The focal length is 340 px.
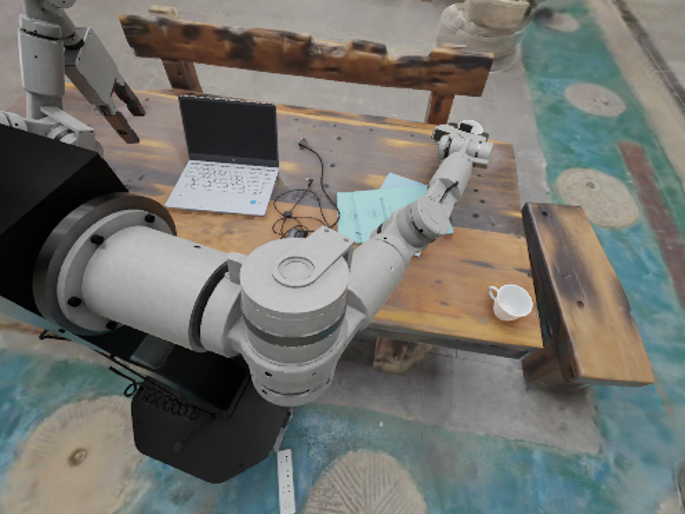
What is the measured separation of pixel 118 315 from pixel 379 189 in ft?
2.91

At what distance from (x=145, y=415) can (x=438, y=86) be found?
187.9 centimetres

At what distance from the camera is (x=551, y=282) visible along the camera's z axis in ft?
4.28

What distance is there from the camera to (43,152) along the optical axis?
401 millimetres

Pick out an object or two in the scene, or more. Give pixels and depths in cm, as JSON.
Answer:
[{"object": "silver laptop", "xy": [231, 138], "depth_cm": 116.9}, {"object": "bench", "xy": [589, 332], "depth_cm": 119.4}, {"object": "white cup", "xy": [508, 306], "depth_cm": 91.6}]

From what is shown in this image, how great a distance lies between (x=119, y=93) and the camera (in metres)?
1.06

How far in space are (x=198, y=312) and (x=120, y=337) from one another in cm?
23.6

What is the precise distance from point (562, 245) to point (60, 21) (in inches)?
70.13

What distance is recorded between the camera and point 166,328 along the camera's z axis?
1.208ft

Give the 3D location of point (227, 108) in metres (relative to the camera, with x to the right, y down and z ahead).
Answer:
(-0.369, -0.488, 1.117)

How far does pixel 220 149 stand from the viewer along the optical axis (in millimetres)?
1195

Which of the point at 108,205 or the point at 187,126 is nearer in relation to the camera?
the point at 108,205

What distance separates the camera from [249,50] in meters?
1.73

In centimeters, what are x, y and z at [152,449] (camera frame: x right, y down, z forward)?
(-59.6, 61.1, 115.9)

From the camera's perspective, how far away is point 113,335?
514mm

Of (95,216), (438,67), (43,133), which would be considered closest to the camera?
(95,216)

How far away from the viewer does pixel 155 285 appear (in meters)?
0.36

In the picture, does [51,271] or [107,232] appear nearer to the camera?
[51,271]
